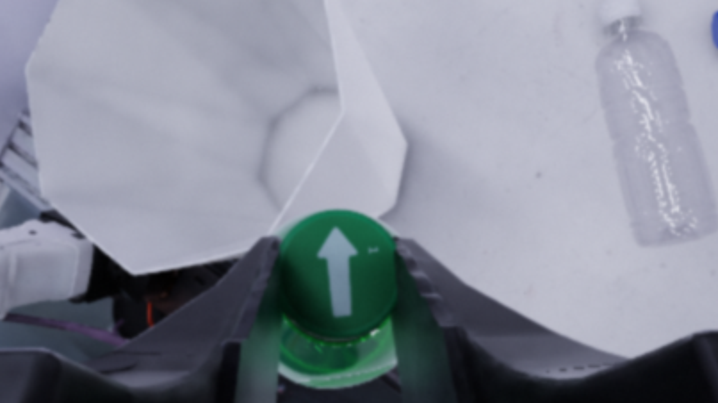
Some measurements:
Operator: distance left right from fingers to the white bin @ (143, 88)? (Unit: mm)
Robot: 149 to the left
Operator: What distance along the pointing axis separates the jaws from the clear plastic bottle @ (658, 198)? (Unit: mm)
Robot: 205
Operator: how far in front of the tool tip is the white bin, along the approach
(Unit: mm)
Robot: 292
